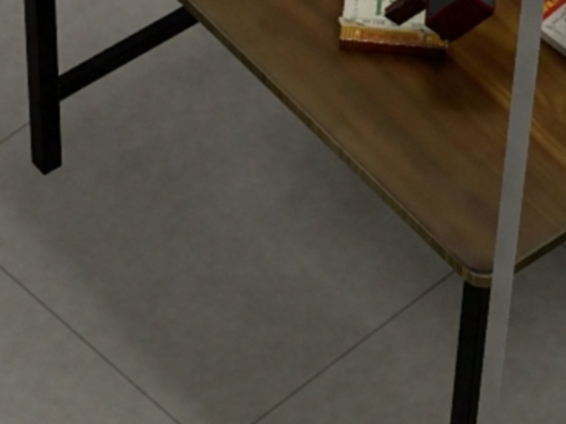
Looking through the camera, the point at (197, 177) is about five hundred twenty centimetres away.
The z-distance from the camera to the point at (91, 351) is five hundred centimetres.
A straight line from the point at (303, 324) to the point at (279, 357) would be six centimetres long.
